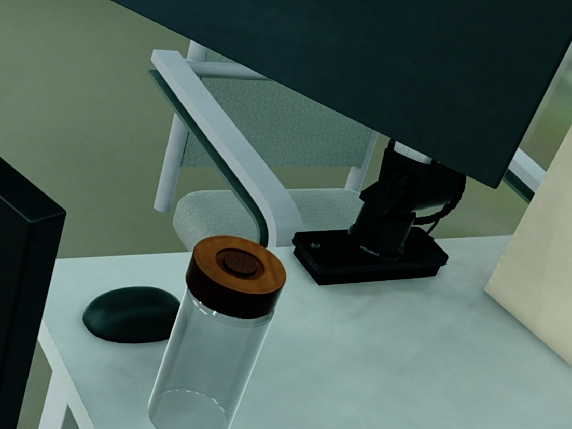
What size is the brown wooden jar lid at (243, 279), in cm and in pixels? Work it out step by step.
Real size ≈ 7.7 cm
Edge pixels: (189, 261), (281, 292)
Apparent size = √((281 - 189)² + (292 - 261)²) = 97 px
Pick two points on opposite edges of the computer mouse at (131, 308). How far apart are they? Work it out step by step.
Real size ≈ 5.9 cm
Edge pixels: (131, 286), (131, 343)
Apparent size = 343 - 286 = 57 px
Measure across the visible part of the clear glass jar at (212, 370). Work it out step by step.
Real size ≈ 7.5 cm
Edge pixels: (163, 355), (247, 382)
Apparent size = √((247 - 163)² + (382 - 355)²) = 88 px
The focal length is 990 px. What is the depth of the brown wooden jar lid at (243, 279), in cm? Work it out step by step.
Depth = focal length × real size / apparent size = 990 × 7.7 / 97 = 78.6 cm
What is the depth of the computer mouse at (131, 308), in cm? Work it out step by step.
Depth = focal length × real size / apparent size = 990 × 5.9 / 57 = 102.5 cm
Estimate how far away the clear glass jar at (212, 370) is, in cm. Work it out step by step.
Depth = focal length × real size / apparent size = 990 × 7.5 / 88 = 84.4 cm
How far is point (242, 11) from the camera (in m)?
0.481
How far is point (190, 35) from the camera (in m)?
0.496
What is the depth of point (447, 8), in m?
0.444
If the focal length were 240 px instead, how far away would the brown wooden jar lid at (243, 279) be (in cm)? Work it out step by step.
Depth = focal length × real size / apparent size = 240 × 7.7 / 97 = 19.1 cm
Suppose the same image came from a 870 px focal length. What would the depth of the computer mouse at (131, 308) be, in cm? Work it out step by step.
Depth = focal length × real size / apparent size = 870 × 5.9 / 57 = 90.1 cm
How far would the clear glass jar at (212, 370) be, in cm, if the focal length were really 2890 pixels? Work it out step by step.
Depth = focal length × real size / apparent size = 2890 × 7.5 / 88 = 246.3 cm
